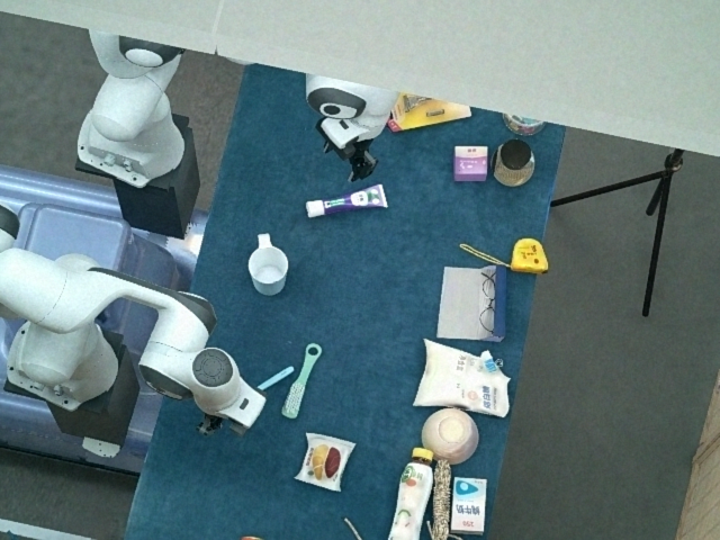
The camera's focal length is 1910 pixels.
Estimate the distance that separates point <123, 224> and the yellow tape measure at <532, 262>. Measure in m. Tell me briefly.
Just about 0.86 metres.
Depth estimate for the yellow tape measure at <532, 262>, please. Measure in m. Answer in a sentence.
It's 3.97 metres away.
How far is the white bag at <441, 379> from the purple toothpaste tube at <375, 197>, in m? Tell me briefly.
Around 0.43 metres.
